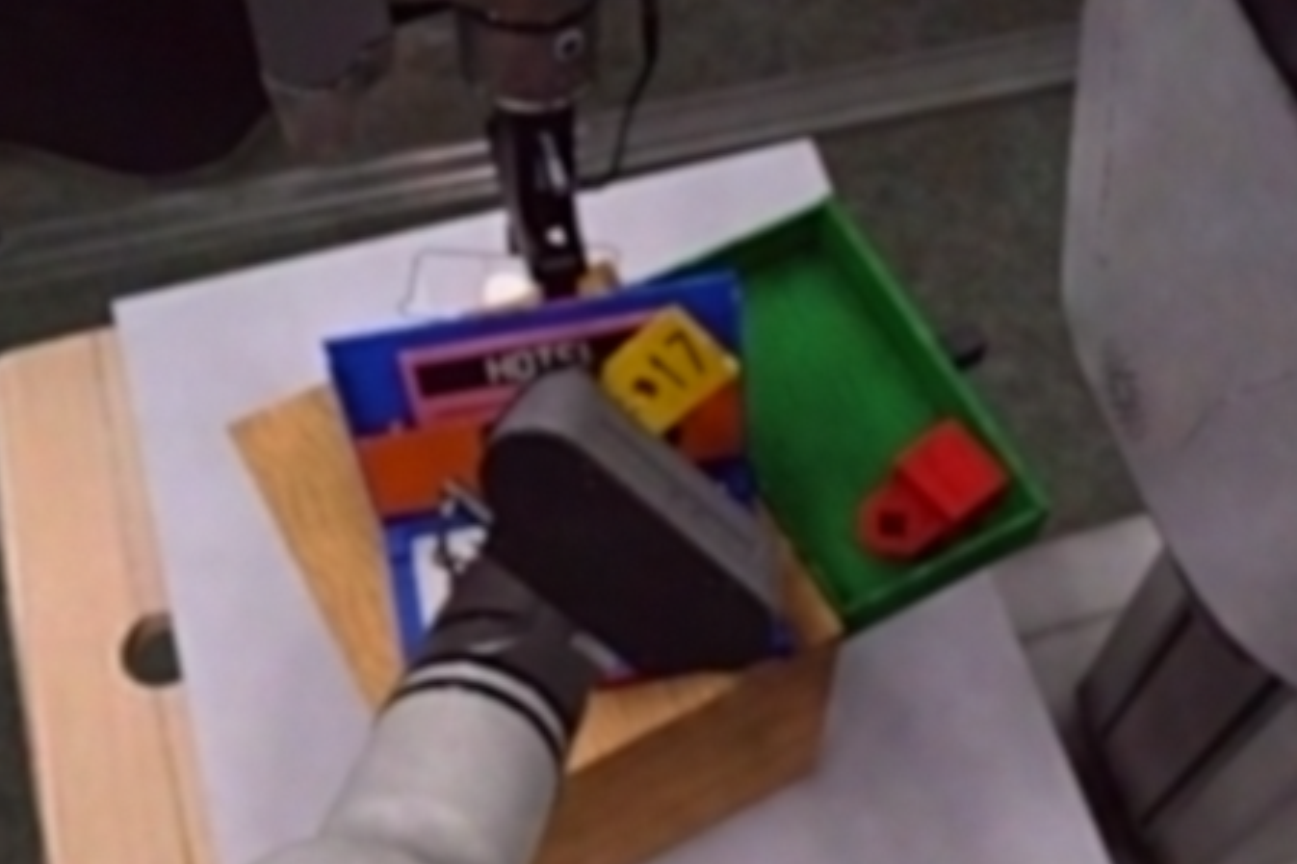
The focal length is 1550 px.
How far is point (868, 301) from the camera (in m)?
0.848
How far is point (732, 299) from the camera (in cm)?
67.3
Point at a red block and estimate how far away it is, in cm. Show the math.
Pixel: (948, 466)
Endpoints: (866, 547), (984, 453)
Apparent size = sqrt((984 - 866)**2 + (547 - 453)**2) = 151 px
True size ~ 7.8 cm
Distance from the camera = focal length * true size / apparent size = 1550 * 7.8 / 151 = 80.1 cm
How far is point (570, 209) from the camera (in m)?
0.679
